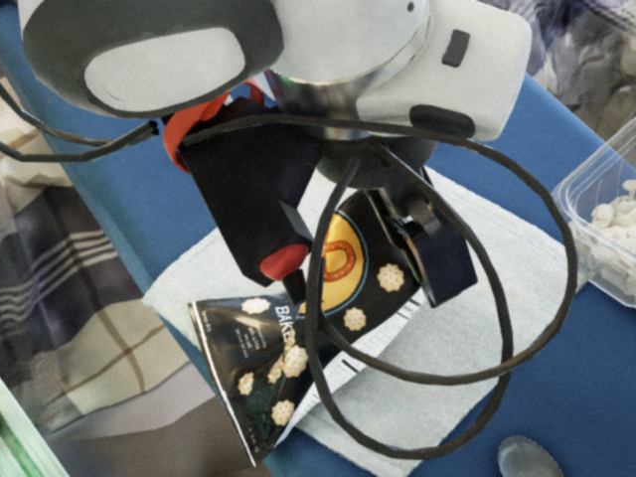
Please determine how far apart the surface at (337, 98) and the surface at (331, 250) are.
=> 0.194 m.
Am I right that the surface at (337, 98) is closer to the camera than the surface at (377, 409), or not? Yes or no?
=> Yes.
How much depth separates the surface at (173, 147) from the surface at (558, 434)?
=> 0.136 m.
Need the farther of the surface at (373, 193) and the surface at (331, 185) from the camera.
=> The surface at (331, 185).
